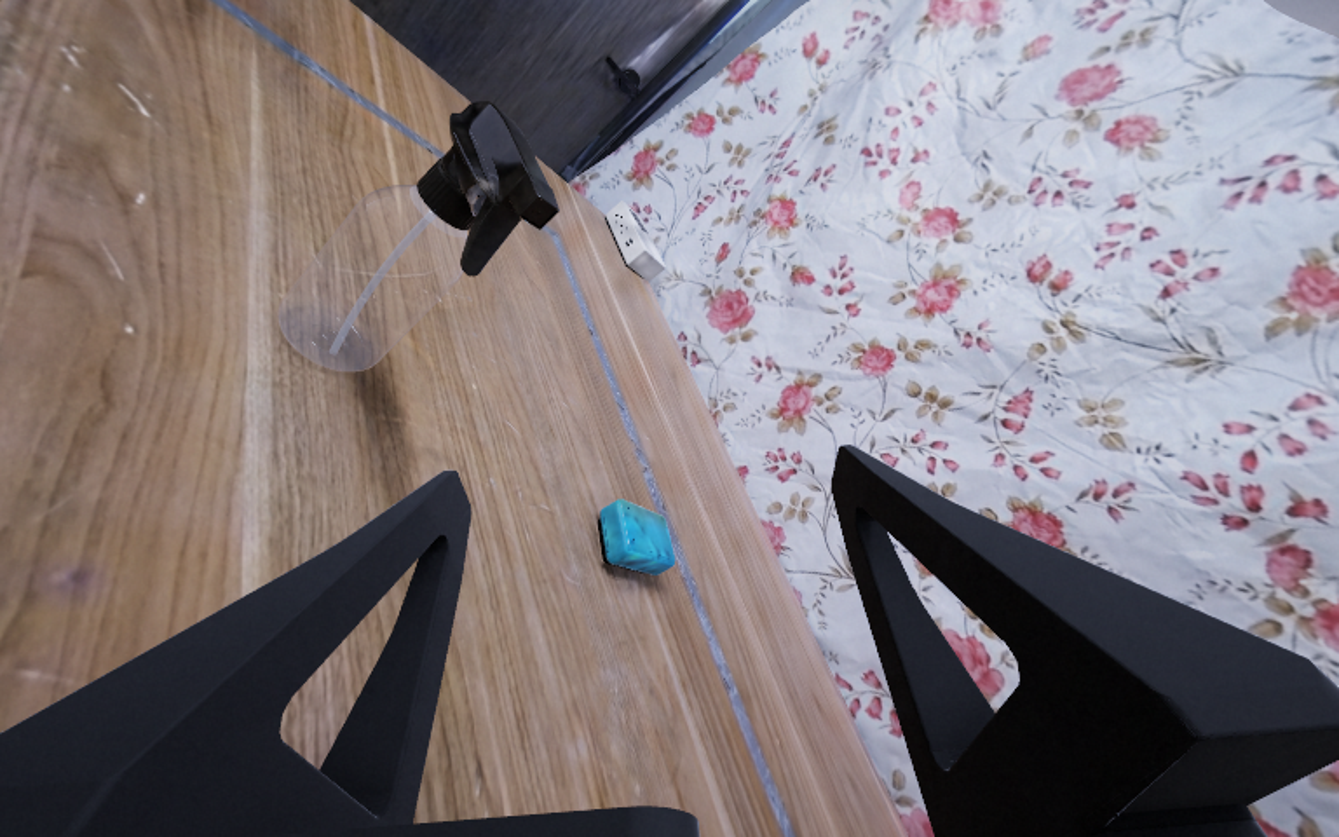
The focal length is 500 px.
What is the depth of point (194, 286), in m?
0.27
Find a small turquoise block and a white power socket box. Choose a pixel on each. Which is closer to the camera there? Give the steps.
Small turquoise block: at (618, 525), depth: about 41.1 cm
White power socket box: at (638, 250), depth: about 89.4 cm
Depths: 41.1 < 89.4
Closer: small turquoise block
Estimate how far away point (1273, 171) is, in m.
0.56
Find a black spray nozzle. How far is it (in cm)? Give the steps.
Location: (475, 197)
Edges: (449, 126), (510, 232)
Size in the image = sqrt((510 - 449)^2 + (232 - 126)^2) = 122 px
True size: about 6.0 cm
Distance from the camera = focal length * true size / size in the image = 500 * 6.0 / 122 = 24.6 cm
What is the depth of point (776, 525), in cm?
74.8
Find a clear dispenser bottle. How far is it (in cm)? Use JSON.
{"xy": [379, 267], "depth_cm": 25.9}
